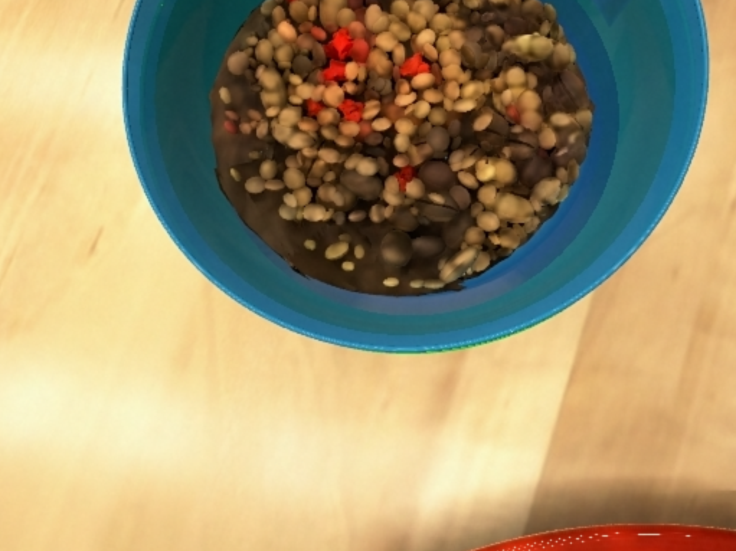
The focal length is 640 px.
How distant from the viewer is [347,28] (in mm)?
155

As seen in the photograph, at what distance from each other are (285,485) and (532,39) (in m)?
0.13

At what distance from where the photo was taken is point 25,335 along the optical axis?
7.44 inches

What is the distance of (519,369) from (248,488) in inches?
3.12

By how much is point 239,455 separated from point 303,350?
0.107 feet

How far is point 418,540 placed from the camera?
171 millimetres

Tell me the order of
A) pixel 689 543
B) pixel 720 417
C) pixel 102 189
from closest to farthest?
pixel 689 543, pixel 720 417, pixel 102 189

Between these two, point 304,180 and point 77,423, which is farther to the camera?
point 77,423

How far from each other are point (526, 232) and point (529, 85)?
3.6 centimetres

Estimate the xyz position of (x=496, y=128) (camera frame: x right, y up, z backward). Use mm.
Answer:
(31, 35, -151)

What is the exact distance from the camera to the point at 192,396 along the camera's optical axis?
0.18 m

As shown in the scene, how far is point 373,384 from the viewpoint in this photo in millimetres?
176

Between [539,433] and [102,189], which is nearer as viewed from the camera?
[539,433]

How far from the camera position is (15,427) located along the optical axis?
186 millimetres

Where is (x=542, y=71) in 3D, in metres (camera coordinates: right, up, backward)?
(0.043, 0.051, -0.154)

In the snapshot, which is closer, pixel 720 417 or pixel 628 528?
pixel 628 528

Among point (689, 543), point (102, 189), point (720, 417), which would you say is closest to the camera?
point (689, 543)

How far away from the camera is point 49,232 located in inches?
7.54

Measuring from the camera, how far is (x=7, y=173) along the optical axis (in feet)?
0.64

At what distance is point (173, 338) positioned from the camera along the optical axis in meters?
0.18

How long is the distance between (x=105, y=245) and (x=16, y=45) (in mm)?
74

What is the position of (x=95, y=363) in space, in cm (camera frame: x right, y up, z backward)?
(-7.8, -2.5, -18.6)
